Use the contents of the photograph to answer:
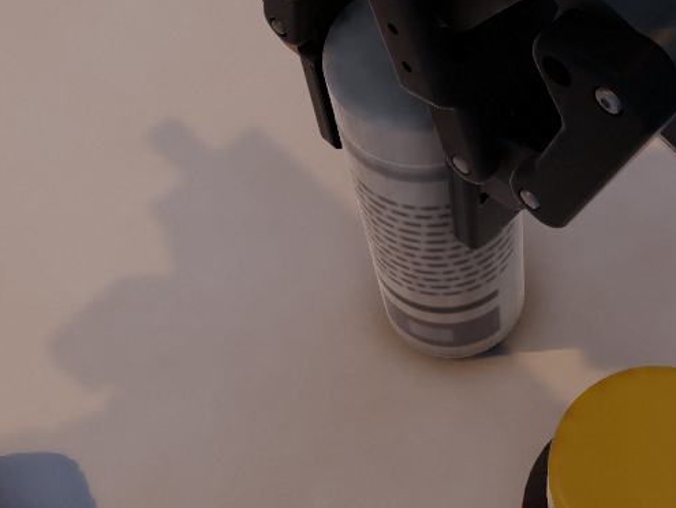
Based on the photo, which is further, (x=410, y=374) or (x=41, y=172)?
(x=41, y=172)

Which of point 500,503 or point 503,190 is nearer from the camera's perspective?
point 503,190

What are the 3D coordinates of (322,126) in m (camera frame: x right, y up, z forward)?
(-0.004, 0.031, 0.284)

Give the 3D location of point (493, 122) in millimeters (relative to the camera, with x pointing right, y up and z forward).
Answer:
(30, 25, 223)

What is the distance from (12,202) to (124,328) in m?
0.064

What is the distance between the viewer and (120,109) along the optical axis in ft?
1.313

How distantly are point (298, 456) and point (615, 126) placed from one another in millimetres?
180

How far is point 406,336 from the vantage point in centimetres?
33.7

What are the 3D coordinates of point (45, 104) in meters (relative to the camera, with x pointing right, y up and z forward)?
(-0.099, 0.051, 0.406)

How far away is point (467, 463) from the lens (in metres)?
0.323

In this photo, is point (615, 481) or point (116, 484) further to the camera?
point (116, 484)

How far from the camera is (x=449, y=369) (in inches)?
13.27

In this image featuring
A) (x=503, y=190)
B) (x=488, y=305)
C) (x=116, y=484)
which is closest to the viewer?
(x=503, y=190)

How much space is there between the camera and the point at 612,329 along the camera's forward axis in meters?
0.336

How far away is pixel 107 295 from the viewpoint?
14.39 inches

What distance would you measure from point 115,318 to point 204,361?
0.033 meters

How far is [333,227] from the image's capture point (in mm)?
366

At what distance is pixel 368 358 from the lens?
0.343 m

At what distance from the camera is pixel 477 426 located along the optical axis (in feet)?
1.075

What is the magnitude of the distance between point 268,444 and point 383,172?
10.9 cm

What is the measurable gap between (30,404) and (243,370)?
2.50 inches

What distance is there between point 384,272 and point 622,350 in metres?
0.077

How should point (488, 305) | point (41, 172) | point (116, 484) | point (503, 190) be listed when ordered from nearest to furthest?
point (503, 190)
point (488, 305)
point (116, 484)
point (41, 172)
